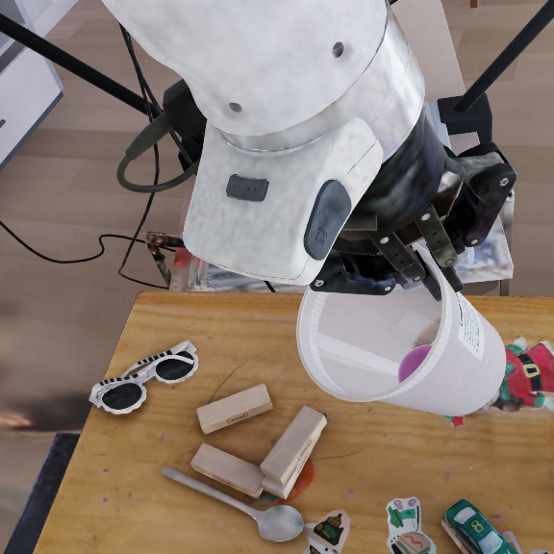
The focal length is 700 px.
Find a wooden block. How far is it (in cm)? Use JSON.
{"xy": [299, 441], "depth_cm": 66.3}
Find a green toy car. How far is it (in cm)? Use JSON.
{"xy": [472, 534], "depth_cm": 56.7}
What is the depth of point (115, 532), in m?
0.67
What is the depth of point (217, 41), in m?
0.23
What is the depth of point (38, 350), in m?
2.16
